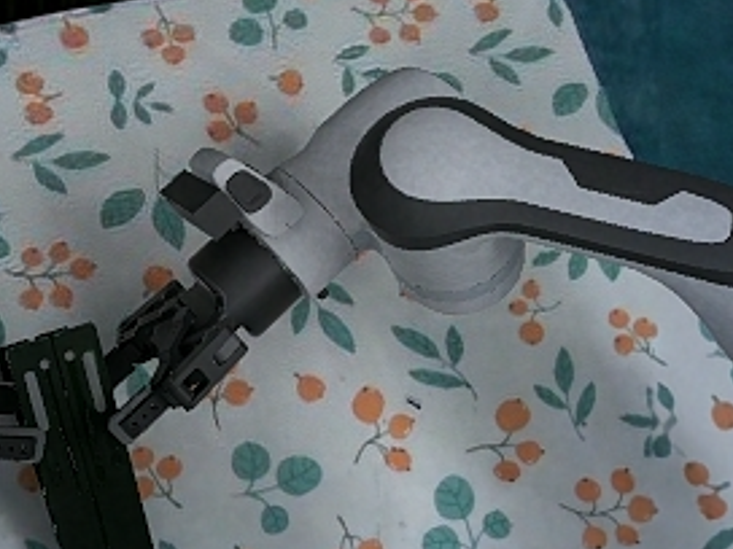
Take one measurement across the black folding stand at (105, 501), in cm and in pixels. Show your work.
Actual size: about 6.5 cm
Endpoints: (51, 519), (139, 490)
Size in the image = sqrt((139 - 51)^2 + (519 - 490)^2) = 93 px
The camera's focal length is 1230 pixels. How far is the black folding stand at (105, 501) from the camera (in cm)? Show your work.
Distance from the camera = focal length * actual size / size in the image = 1230 * 6.5 / 93 = 86.0 cm
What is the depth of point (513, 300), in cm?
106.4
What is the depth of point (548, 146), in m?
0.740
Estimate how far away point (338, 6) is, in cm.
115.4
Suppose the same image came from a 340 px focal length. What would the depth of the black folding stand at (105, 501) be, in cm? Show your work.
Distance from the camera = focal length * actual size / size in the image = 340 * 6.5 / 93 = 23.8 cm
